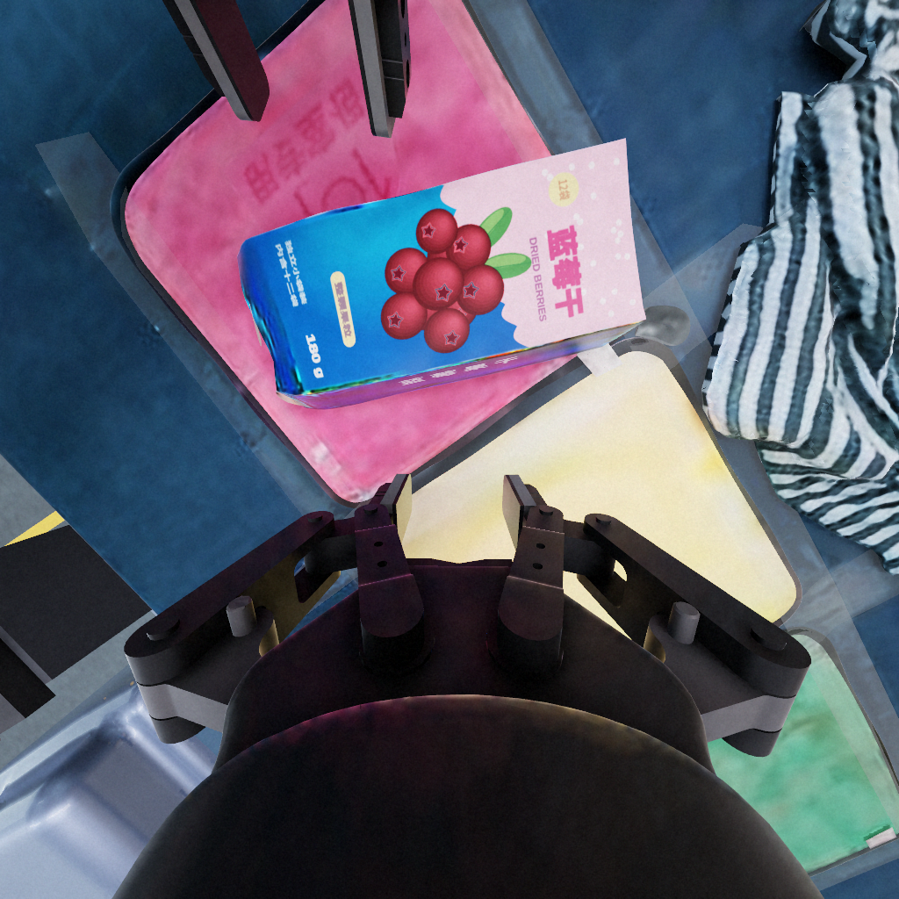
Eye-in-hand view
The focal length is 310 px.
To point my fingers straight at pixel 870,658, up or down in my image? down
how far do the fingers have to go forward to get to pixel 870,658 3.1in
Relative to the hand, does pixel 820,487 fall on the left or right? right
In the image from the wrist camera, what shift lines the gripper up on pixel 499,320? right: 1.0in, up: 3.5in
Going 5in along the direction the fingers point: short of pixel 820,487 still? no
